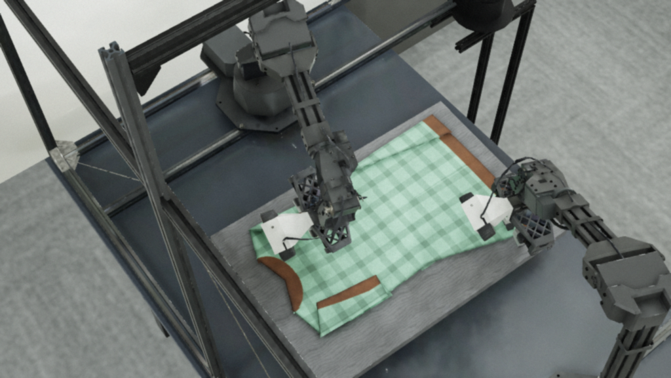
Quick sanity check: point 533,128 more than 5 m out from the camera? (yes/no)
Answer: No.
From the camera's viewpoint, is point 383,2 closer in than point 303,39? (yes/no)
Answer: No.
What's the camera depth reading for point 413,317 in meters? A rough figure will do. Use a full sentence.
Answer: The camera is separated from point 413,317 by 1.5 m.
I'd like to know which is nearer the camera: point 438,289 or point 58,317. Use a full sentence.
Answer: In the comparison between point 438,289 and point 58,317, the closer to the camera is point 438,289.
What's the camera depth reading for point 244,187 in meters? A rough figure will do. Use a full sentence.
Answer: Seen from the camera, point 244,187 lies at a depth of 1.8 m.
How far is it from point 303,39 over to point 533,128 in meters? A rough figure will do. Use a full sentence.
Answer: Measured point to point, point 303,39 and point 533,128 are 1.5 m apart.
